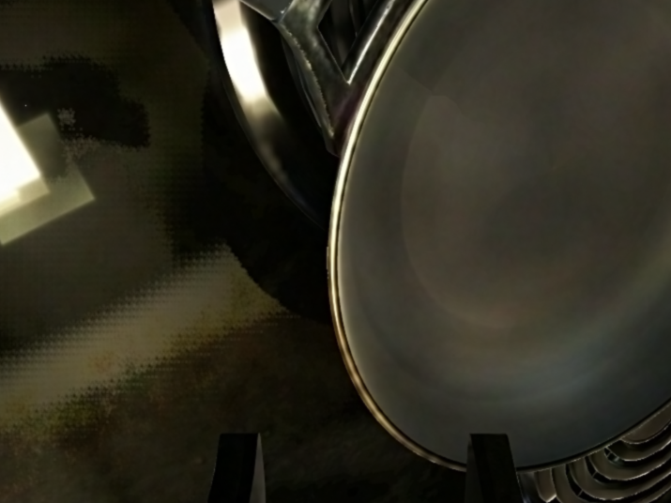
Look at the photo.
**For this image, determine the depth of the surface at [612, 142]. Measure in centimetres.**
From the viewpoint of this photo, the surface at [612, 142] is 28.5cm away.

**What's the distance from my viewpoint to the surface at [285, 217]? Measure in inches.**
The surface at [285, 217] lies at roughly 10.1in from the camera.

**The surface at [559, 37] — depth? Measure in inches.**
The camera is separated from the surface at [559, 37] by 10.0in.

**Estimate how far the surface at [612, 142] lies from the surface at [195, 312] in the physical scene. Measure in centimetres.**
Measured in 3D, the distance from the surface at [195, 312] to the surface at [612, 142] is 16.3cm.

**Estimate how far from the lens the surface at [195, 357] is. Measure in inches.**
The surface at [195, 357] lies at roughly 10.3in from the camera.

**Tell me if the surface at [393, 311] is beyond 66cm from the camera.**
No

